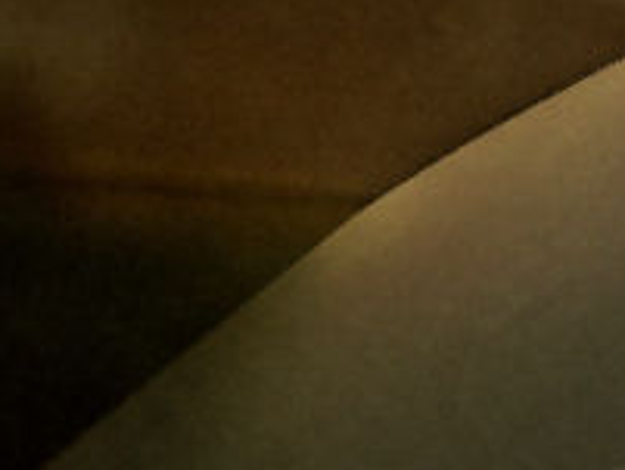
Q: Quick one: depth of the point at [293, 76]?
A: About 98.8 centimetres
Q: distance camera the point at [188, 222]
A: About 110.9 centimetres
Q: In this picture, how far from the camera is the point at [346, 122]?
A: About 97.9 centimetres
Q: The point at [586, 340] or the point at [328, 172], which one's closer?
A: The point at [586, 340]
